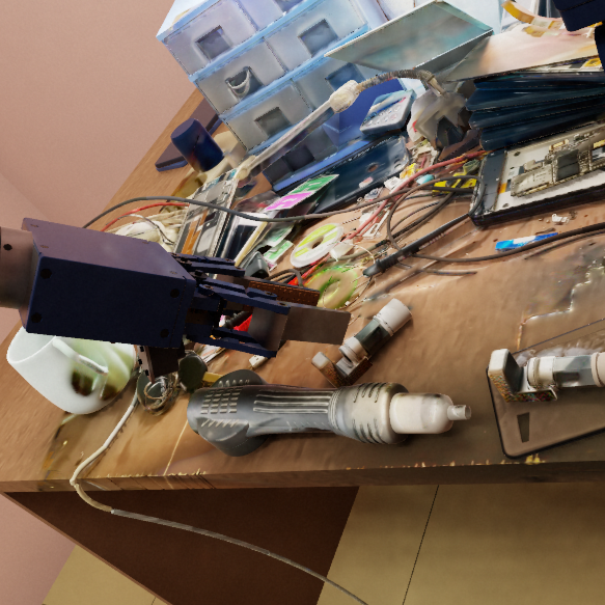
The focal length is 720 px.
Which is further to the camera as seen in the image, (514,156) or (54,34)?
(54,34)

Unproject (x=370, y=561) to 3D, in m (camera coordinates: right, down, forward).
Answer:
(0.123, 0.467, 1.294)

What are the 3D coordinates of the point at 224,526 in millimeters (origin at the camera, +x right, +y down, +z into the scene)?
(-125, 360, 1154)

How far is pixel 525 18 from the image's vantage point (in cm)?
55.0

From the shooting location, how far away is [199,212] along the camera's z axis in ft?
2.39

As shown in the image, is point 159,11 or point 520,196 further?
point 159,11

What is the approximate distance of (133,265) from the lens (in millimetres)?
376

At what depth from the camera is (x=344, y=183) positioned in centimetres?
68.9

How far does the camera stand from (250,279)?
1.525ft

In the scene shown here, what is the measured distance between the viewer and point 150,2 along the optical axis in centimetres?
118.7

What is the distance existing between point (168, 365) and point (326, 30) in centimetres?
38.7

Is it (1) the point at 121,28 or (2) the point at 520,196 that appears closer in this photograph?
(2) the point at 520,196

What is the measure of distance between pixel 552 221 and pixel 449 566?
2.868 feet

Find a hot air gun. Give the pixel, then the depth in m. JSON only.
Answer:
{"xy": [388, 411], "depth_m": 0.414}

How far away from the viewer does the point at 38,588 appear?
1749 mm

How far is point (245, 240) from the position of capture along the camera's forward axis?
0.67 metres

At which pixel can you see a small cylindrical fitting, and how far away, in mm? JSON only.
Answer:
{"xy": [358, 347], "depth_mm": 488}

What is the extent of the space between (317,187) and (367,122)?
3.26 inches

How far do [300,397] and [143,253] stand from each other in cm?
13.7
